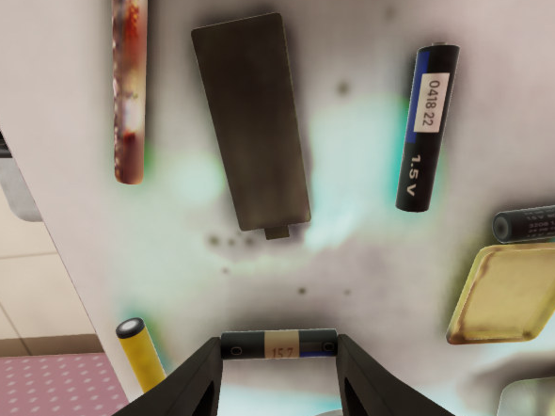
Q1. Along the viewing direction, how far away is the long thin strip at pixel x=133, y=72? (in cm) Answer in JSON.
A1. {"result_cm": 8.0}

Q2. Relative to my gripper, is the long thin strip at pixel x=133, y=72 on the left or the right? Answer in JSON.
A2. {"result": "left"}

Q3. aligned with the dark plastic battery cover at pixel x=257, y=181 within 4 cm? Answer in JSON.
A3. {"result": false}

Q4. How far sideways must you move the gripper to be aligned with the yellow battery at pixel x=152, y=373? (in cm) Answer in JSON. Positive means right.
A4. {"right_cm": -5.1}

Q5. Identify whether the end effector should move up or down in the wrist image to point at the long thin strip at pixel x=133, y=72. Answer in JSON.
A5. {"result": "up"}

